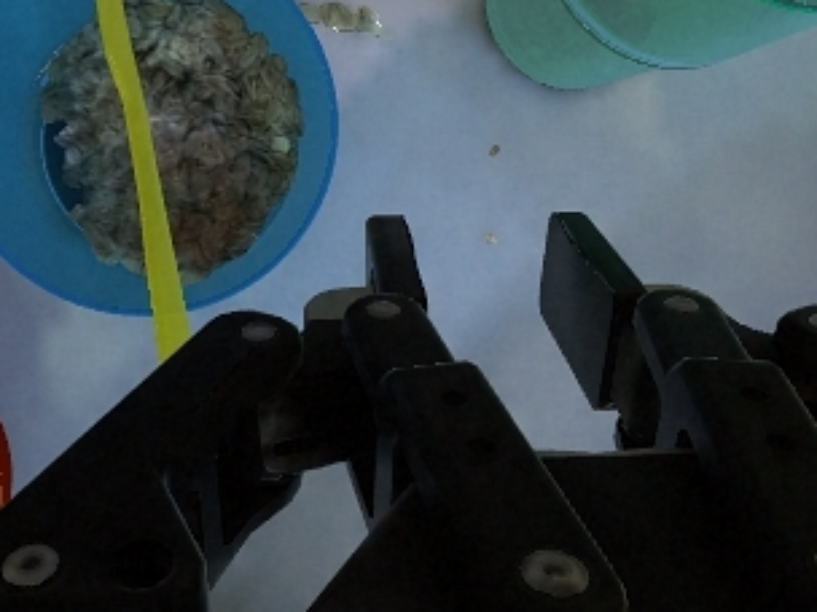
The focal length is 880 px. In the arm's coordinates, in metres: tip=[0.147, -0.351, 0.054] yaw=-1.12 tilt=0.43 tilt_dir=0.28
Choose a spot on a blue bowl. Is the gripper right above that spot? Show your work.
Blue bowl: at (25, 234)
Spot straight below the gripper: (358, 252)
Offset right in the image ≈ -0.114 m
Offset up in the image ≈ 0.006 m
Image right, in the arm's axes = (cos(yaw), sin(yaw)) = (cos(-1.12), sin(-1.12)) = (0.436, -0.900)
Image up, in the arm's axes = (-sin(yaw), cos(yaw)) = (0.900, 0.436)
Move = offset right × image right + offset up × image up = -0.114 × (0.436, -0.900) + 0.006 × (0.900, 0.436) = (-0.044, 0.105) m
New position = tip + move = (0.147, -0.351) + (-0.044, 0.105) = (0.103, -0.246) m
Distance to move = √((-0.044)² + 0.105²) = 0.114 m
Lined up (within 0.02 m)? 0.114 ≥ 0.02, so no
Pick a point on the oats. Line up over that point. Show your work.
Oats: at (267, 76)
Spot straight below the gripper: (358, 252)
Offset right in the image ≈ -0.034 m
Offset up in the image ≈ 0.060 m
Image right, in the arm's axes = (cos(yaw), sin(yaw)) = (cos(-1.12), sin(-1.12)) = (0.436, -0.900)
Image up, in the arm's axes = (-sin(yaw), cos(yaw)) = (0.900, 0.436)
Move = offset right × image right + offset up × image up = -0.034 × (0.436, -0.900) + 0.060 × (0.900, 0.436) = (0.039, 0.057) m
New position = tip + move = (0.147, -0.351) + (0.039, 0.057) = (0.186, -0.294) m
Distance to move = √(0.039² + 0.057²) = 0.069 m
Already lined up (within 0.02 m)? 0.069 ≥ 0.02, so no
